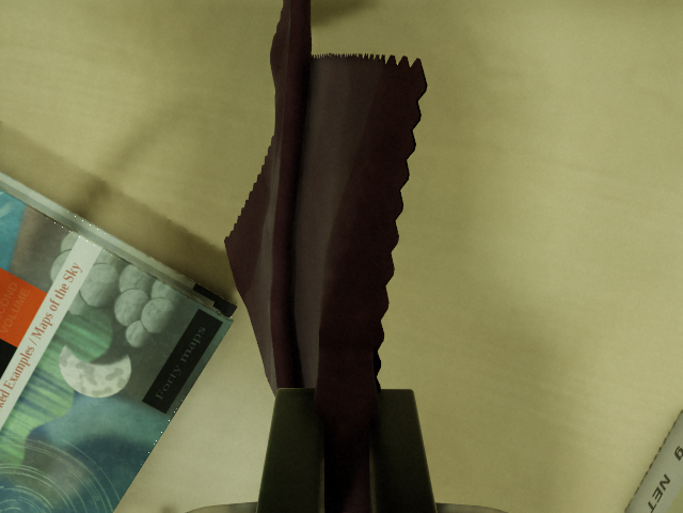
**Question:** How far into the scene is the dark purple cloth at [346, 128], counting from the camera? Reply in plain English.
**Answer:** The camera is 13.6 centimeters from the dark purple cloth at [346, 128].

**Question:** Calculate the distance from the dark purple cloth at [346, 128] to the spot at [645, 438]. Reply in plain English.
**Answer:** approx 33.8 centimeters

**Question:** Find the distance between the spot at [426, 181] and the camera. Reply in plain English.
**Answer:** The depth is 35.7 centimeters.

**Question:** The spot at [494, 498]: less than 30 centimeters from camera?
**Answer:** No.

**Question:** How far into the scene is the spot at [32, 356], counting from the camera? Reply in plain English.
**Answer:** The depth is 34.9 centimeters.

